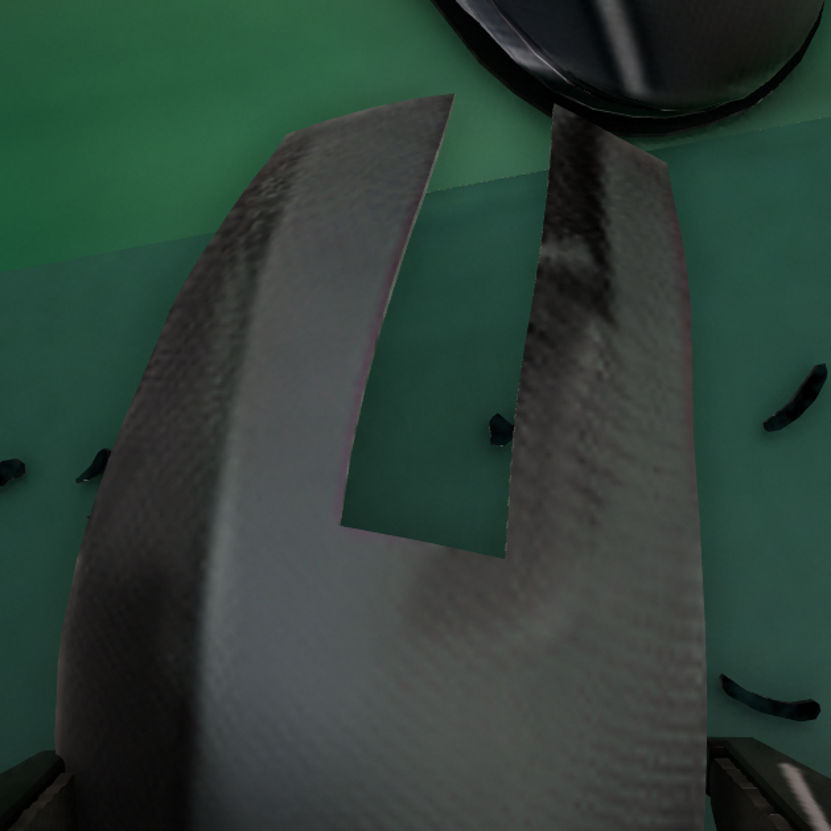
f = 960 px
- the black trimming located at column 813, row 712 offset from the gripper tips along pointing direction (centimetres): 2.8
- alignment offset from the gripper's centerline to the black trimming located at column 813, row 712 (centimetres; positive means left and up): [-5.3, -1.6]
